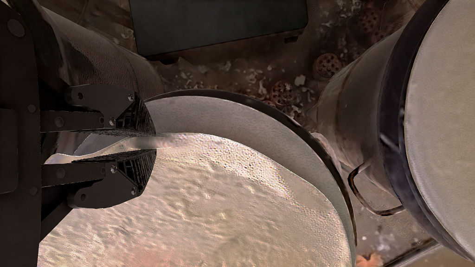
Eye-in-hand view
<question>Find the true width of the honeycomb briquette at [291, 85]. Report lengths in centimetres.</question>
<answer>around 10.2 cm</answer>
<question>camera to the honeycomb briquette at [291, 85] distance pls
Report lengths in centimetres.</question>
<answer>around 97.1 cm</answer>
